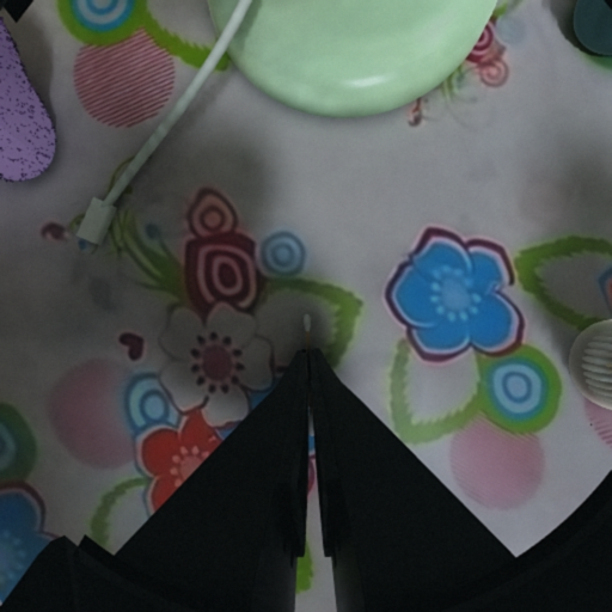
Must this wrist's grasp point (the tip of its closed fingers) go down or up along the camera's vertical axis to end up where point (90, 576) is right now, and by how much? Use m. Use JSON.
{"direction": "up", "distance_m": 0.016}

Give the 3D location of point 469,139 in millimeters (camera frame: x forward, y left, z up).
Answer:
(109, -101, 103)

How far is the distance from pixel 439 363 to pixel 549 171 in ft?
0.446

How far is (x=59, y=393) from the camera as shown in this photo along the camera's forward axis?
0.362ft

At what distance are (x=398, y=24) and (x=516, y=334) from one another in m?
0.181

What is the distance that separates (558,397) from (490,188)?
0.436 feet

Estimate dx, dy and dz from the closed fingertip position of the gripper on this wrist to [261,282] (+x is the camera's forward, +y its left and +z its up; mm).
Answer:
(12, 29, 43)

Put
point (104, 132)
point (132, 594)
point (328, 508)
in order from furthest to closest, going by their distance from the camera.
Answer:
point (104, 132) → point (328, 508) → point (132, 594)

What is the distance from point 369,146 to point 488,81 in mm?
83

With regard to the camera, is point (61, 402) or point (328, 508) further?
point (61, 402)

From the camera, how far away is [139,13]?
0.113m

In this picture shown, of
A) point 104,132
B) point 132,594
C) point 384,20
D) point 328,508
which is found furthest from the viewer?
point 104,132

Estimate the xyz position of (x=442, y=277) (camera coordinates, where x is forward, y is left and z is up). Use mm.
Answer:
(108, -84, 17)

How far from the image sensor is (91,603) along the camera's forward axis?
0.008 metres

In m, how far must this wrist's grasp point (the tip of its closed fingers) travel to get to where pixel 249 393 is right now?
0.046

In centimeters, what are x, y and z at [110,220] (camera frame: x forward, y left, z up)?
(11.1, 12.2, 5.3)

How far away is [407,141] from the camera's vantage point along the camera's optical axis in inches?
4.32

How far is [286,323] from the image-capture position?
0.110m

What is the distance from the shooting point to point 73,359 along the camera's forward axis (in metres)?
0.110

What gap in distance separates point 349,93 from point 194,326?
163 mm

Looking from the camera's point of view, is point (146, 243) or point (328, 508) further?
point (146, 243)

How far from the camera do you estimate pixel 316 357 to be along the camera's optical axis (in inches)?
3.25

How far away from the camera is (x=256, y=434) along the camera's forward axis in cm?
4.2

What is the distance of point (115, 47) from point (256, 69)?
3.81 inches

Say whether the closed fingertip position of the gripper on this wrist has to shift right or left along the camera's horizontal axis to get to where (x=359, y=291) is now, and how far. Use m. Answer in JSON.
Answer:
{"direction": "right", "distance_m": 0.031}

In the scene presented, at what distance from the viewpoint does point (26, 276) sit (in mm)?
111

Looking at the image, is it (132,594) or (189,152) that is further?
(189,152)
